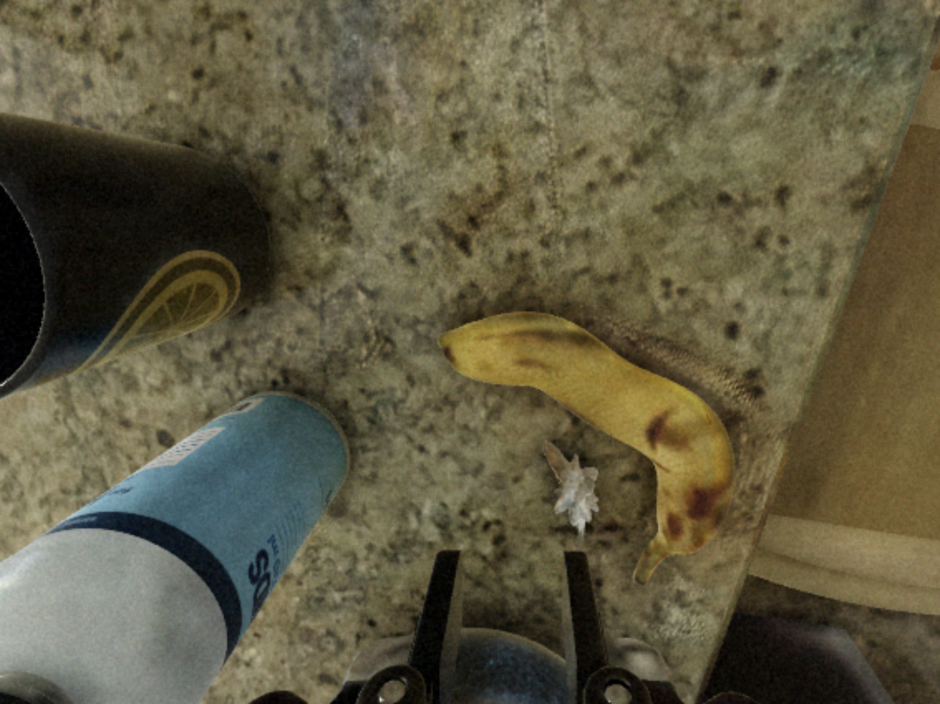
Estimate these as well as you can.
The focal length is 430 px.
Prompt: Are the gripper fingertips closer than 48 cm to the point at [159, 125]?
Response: yep

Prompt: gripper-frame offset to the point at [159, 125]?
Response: 16.0 cm to the left, 15.3 cm up, 8.7 cm forward

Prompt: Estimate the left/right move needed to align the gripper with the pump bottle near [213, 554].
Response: 9.2 cm to the left

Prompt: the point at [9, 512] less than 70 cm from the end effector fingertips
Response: yep

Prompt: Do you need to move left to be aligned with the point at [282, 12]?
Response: yep

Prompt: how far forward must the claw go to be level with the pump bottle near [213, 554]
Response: 0.9 cm

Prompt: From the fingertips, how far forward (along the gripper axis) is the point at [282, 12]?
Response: 8.1 cm

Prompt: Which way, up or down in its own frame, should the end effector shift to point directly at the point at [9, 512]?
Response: down

